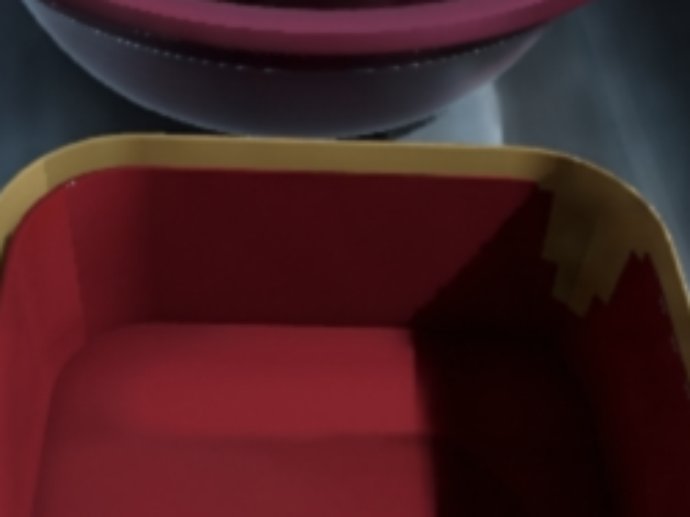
**Question:** Depth estimate for pixel (573, 325), please. I need it in centimeters. Tell me briefly.
**Answer:** Estimated at 43.7cm.

**Question:** What's the straight distance from the red yellow container at (581, 226) over to pixel (122, 515) (centimeters)? Tell me briefly.
**Answer:** Looks like 17.2cm.

**Question:** Need depth of pixel (122, 515) from the camera. I need it in centimeters. Tell me briefly.
**Answer:** The depth is 39.4cm.

**Question:** What's the spatial distance between pixel (551, 347) and pixel (259, 185) (centimeters)? Tell me briefly.
**Answer:** I'd say 12.3cm.

**Question:** What's the range from the camera to the red yellow container at (581, 226) (centimeters)? Tell me briefly.
**Answer:** The depth is 41.1cm.

**Question:** How distant is pixel (523, 490) from pixel (191, 210) (centimeters)? Tell me briefly.
**Answer:** They're about 14.0cm apart.

**Question:** From this vantage point, how far off is pixel (523, 490) (centimeters)? Tell me briefly.
**Answer:** The camera is 41.2cm from pixel (523, 490).

